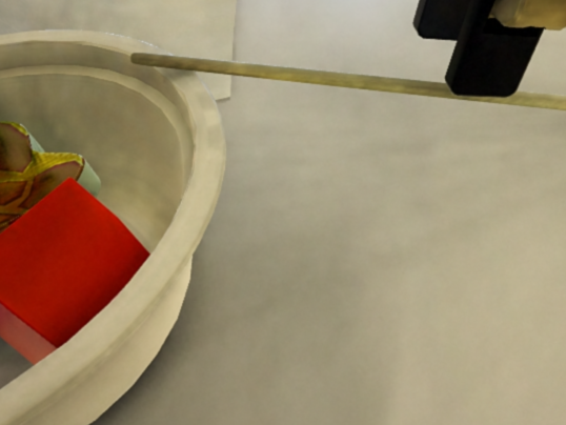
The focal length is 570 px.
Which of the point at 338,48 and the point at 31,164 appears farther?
the point at 338,48

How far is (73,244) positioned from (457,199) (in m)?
0.13

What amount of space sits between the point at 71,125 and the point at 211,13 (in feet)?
0.44

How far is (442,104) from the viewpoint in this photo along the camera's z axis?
0.790ft

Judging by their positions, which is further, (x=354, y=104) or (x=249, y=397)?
(x=354, y=104)

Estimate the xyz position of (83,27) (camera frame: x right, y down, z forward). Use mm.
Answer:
(-108, -101, 310)

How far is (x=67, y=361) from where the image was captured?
11.3 cm

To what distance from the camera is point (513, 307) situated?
0.17 metres

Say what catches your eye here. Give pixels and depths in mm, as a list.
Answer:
- chopstick (228,67): 174 mm

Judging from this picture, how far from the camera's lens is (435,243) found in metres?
0.19

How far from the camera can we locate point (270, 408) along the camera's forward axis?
0.16 metres

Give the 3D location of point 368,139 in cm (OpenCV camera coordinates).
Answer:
(3.6, -3.1, 23.2)

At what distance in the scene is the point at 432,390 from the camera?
16.0 cm

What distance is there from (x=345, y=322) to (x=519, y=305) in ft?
0.18

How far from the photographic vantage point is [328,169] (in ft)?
0.73

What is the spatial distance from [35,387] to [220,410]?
6.6 centimetres

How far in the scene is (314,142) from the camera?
0.23m
